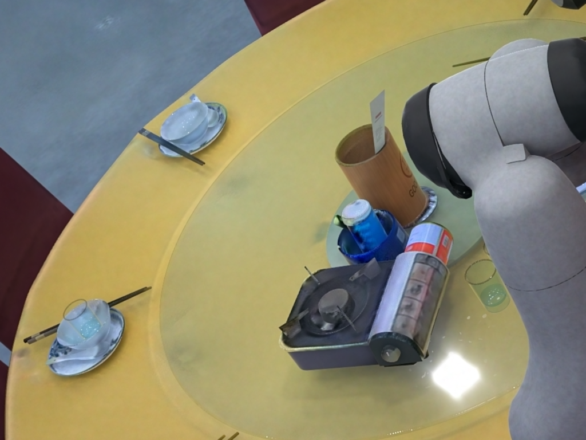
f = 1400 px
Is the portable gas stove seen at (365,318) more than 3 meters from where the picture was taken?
nope
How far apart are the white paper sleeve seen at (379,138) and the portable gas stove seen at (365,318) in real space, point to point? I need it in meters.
approx. 0.30 meters
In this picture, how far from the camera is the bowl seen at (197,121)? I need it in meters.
approx. 2.94 meters
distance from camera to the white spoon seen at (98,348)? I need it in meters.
approx. 2.55 meters
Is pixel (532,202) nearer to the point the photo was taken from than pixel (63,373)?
yep
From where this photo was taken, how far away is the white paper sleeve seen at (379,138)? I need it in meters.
approx. 2.24 meters
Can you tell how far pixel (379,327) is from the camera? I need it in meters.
approx. 2.08 meters
